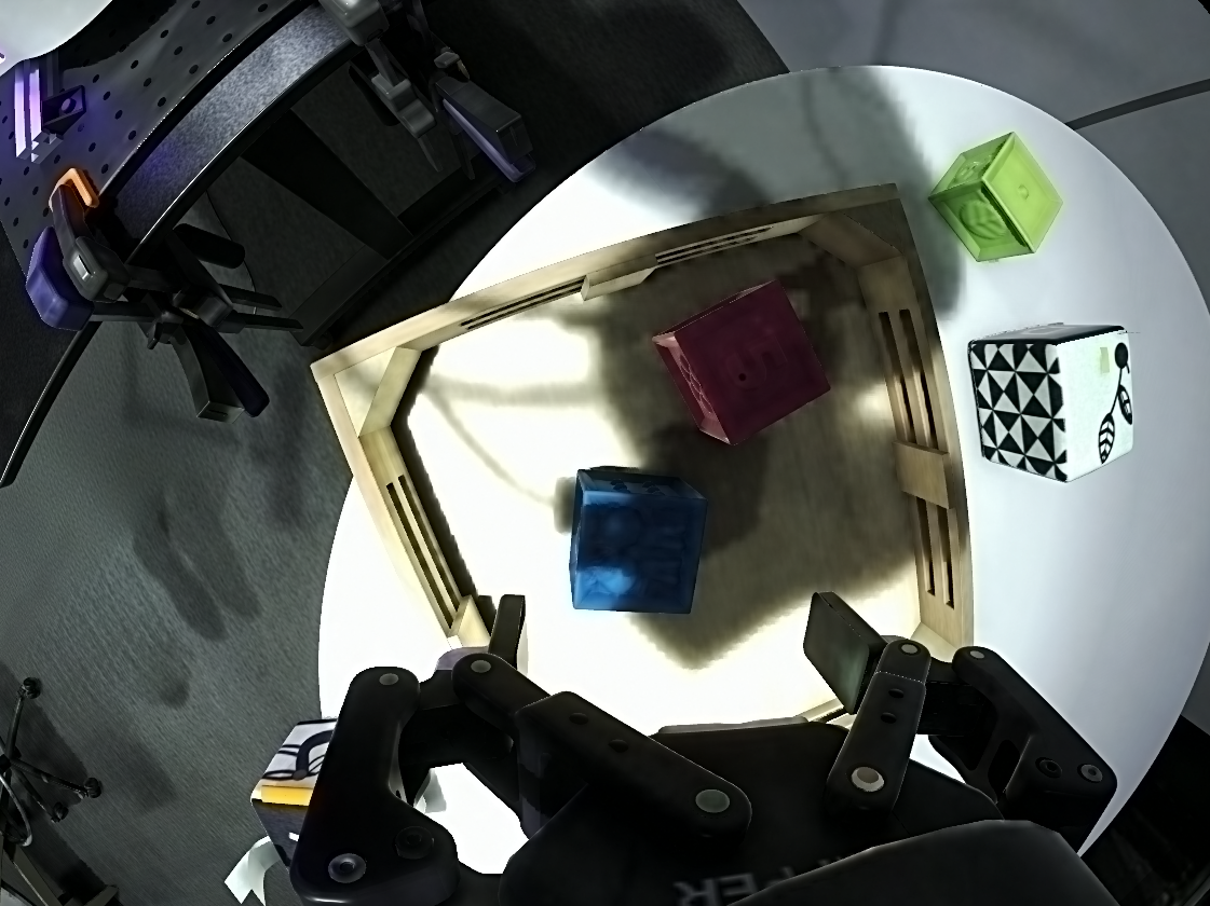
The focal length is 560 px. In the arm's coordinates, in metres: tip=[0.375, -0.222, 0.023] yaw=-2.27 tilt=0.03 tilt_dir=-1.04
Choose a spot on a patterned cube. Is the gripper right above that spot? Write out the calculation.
Patterned cube: pixel (1032, 402)
Where the gripper would land: (635, 540)
Gap right in the image ≈ 0.224 m
Gap up in the image ≈ 0.079 m
Image right, in the arm's axes = (cos(yaw), sin(yaw)) = (cos(-2.27), sin(-2.27)) = (-0.644, -0.765)
Image up, in the arm's axes = (-sin(yaw), cos(yaw)) = (0.765, -0.644)
Move = gap right × image right + gap up × image up = 0.224 × (-0.644, -0.765) + 0.079 × (0.765, -0.644) = (-0.084, -0.222) m
New position = tip + move = (0.375, -0.222) + (-0.084, -0.222) = (0.291, -0.444) m
Length of the move = √((-0.084)² + (-0.222)²) = 0.237 m
Lined up (within 0.02 m)? 0.237 ≥ 0.02, so no
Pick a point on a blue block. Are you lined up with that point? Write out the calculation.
Blue block: pixel (624, 546)
Where the gripper would land: (635, 540)
Gap right in the image ≈ -0.005 m
Gap up in the image ≈ -0.003 m
Image right, in the arm's axes = (cos(yaw), sin(yaw)) = (cos(-2.27), sin(-2.27)) = (-0.644, -0.765)
Image up, in the arm's axes = (-sin(yaw), cos(yaw)) = (0.765, -0.644)
Move = gap right × image right + gap up × image up = -0.005 × (-0.644, -0.765) + (-0.003) × (0.765, -0.644) = (0.001, 0.006) m
New position = tip + move = (0.375, -0.222) + (0.001, 0.006) = (0.376, -0.216) m
Length of the move = √(0.001² + 0.006²) = 0.006 m
Lined up (within 0.02 m)? 0.006 < 0.02, so yes
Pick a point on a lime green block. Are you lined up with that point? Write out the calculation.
Lime green block: pixel (994, 211)
Where the gripper would land: (635, 540)
Gap right in the image ≈ 0.201 m
Gap up in the image ≈ 0.185 m
Image right, in the arm's axes = (cos(yaw), sin(yaw)) = (cos(-2.27), sin(-2.27)) = (-0.644, -0.765)
Image up, in the arm's axes = (-sin(yaw), cos(yaw)) = (0.765, -0.644)
Move = gap right × image right + gap up × image up = 0.201 × (-0.644, -0.765) + 0.185 × (0.765, -0.644) = (0.012, -0.273) m
New position = tip + move = (0.375, -0.222) + (0.012, -0.273) = (0.387, -0.495) m
Length of the move = √(0.012² + (-0.273)²) = 0.273 m
Lined up (within 0.02 m)? 0.273 ≥ 0.02, so no
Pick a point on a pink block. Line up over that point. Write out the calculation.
Pink block: pixel (744, 373)
Where the gripper would land: (635, 540)
Gap right in the image ≈ 0.043 m
Gap up in the image ≈ 0.074 m
Image right, in the arm's axes = (cos(yaw), sin(yaw)) = (cos(-2.27), sin(-2.27)) = (-0.644, -0.765)
Image up, in the arm's axes = (-sin(yaw), cos(yaw)) = (0.765, -0.644)
Move = gap right × image right + gap up × image up = 0.043 × (-0.644, -0.765) + 0.074 × (0.765, -0.644) = (0.029, -0.081) m
New position = tip + move = (0.375, -0.222) + (0.029, -0.081) = (0.404, -0.303) m
Length of the move = √(0.029² + (-0.081)²) = 0.086 m
Already lined up (within 0.02 m)? 0.086 ≥ 0.02, so no
